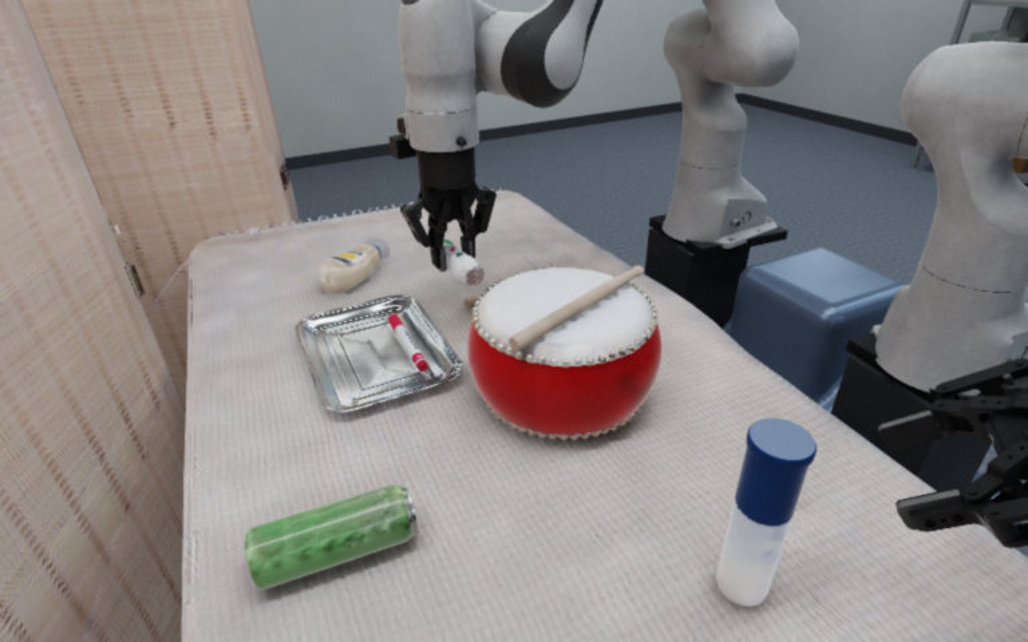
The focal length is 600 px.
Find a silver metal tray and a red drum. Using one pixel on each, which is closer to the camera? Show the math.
Silver metal tray: pixel (348, 336), depth: about 90.6 cm
Red drum: pixel (586, 356), depth: about 64.0 cm
Compare the depths: 64.0 < 90.6
Closer: red drum
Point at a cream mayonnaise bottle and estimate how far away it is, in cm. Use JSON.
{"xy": [363, 260], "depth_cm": 104.3}
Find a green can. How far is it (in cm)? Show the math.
Position in the image: (327, 531)
Edge pixels: (320, 505), (339, 564)
Size in the image = sqrt((339 - 320)^2 + (564 - 505)^2) = 62 px
True size: about 5.6 cm
Distance from the camera = focal length * true size / size in the image = 600 * 5.6 / 62 = 54.2 cm
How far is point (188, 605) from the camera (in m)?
0.54
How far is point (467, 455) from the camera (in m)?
0.69
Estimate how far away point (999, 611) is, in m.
0.52
